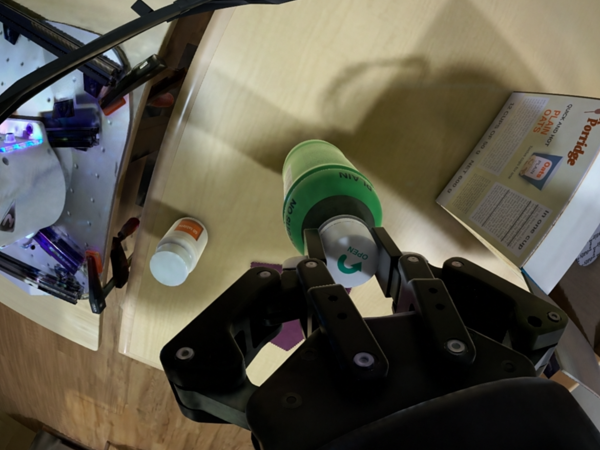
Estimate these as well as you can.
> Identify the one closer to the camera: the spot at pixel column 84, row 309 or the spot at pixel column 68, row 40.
spot at pixel column 68, row 40
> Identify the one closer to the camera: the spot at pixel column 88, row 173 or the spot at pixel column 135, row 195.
spot at pixel column 88, row 173
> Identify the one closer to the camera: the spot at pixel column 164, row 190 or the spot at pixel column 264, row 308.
spot at pixel column 264, row 308
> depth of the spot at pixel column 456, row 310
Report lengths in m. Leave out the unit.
0.087
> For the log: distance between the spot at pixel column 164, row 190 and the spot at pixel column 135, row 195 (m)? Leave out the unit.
0.915
